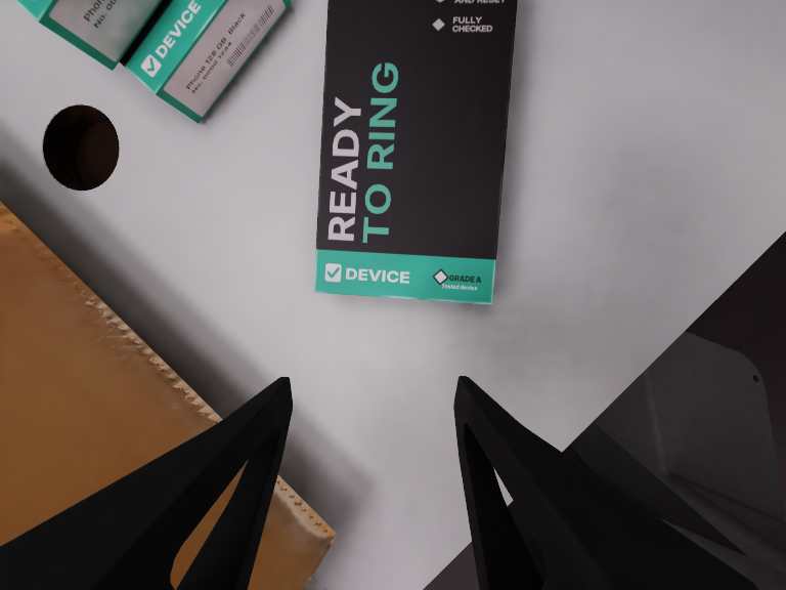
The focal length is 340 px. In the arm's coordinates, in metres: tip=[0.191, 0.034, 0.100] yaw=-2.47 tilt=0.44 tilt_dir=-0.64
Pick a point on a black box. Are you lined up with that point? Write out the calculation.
Black box: at (402, 151)
Going straight down, the gripper lands at: (400, 331)
Offset right in the image ~ -0.002 m
Offset up in the image ~ 0.110 m
Image right, in the arm's axes = (cos(yaw), sin(yaw)) = (cos(-2.47), sin(-2.47)) = (-0.783, -0.622)
Image up, in the arm's axes = (-sin(yaw), cos(yaw)) = (0.622, -0.783)
Move = offset right * image right + offset up * image up = -0.002 * (-0.783, -0.622) + 0.110 * (0.622, -0.783) = (0.070, -0.085) m
New position = tip + move = (0.191, 0.034) + (0.070, -0.085) = (0.261, -0.051) m
Distance to move = sqrt(0.070**2 + (-0.085)**2) = 0.110 m
Lined up (within 0.02 m)? 0.110 >= 0.02, so no
